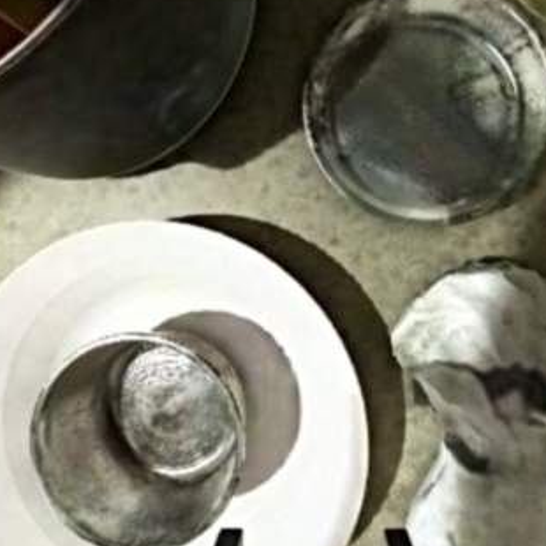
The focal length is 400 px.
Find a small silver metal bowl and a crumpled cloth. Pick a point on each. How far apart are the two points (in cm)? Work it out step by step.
Small silver metal bowl: at (127, 450), depth ~ 24.3 cm
Crumpled cloth: at (497, 501), depth ~ 17.6 cm
Difference across the image ~ 19.7 cm
Depth difference = 24.3 - 17.6 = 6.7 cm
Straight-line distance = sqrt(difference across the image**2 + depth difference**2) = sqrt(19.7**2 + 6.7**2) = 20.8 cm
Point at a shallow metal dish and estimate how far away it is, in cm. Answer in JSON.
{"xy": [425, 59], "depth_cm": 23.0}
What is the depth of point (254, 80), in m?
0.240
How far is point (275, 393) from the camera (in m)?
0.236
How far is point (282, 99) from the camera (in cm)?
23.9
